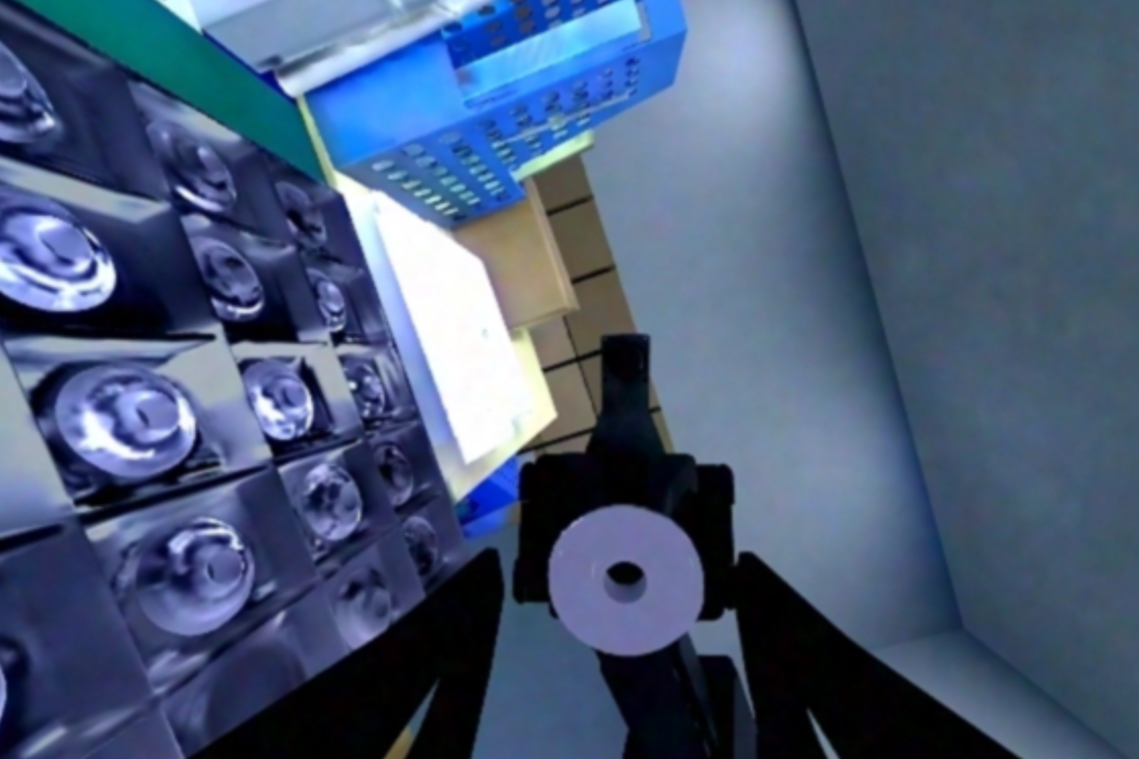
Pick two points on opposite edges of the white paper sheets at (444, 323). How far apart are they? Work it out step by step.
True span ~ 23.3 cm
Opposite edges: (404, 211), (490, 449)
Apparent span = sqrt((490 - 404)**2 + (449 - 211)**2) = 253 px
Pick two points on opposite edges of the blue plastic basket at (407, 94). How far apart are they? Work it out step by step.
True span ~ 31.5 cm
Opposite edges: (350, 178), (683, 10)
Apparent span = sqrt((683 - 350)**2 + (178 - 10)**2) = 373 px
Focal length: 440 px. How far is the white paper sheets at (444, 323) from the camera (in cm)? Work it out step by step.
Distance = focal length * true span / apparent span = 440 * 23.3 / 253 = 40.5 cm
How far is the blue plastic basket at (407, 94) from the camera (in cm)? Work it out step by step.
Distance = focal length * true span / apparent span = 440 * 31.5 / 373 = 37.2 cm
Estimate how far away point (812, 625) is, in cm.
6.9
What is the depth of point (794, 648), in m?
0.068
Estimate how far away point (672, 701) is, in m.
0.296
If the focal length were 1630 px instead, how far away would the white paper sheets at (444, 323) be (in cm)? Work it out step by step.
Distance = focal length * true span / apparent span = 1630 * 23.3 / 253 = 150.1 cm
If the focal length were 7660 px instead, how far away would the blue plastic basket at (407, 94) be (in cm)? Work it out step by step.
Distance = focal length * true span / apparent span = 7660 * 31.5 / 373 = 646.9 cm
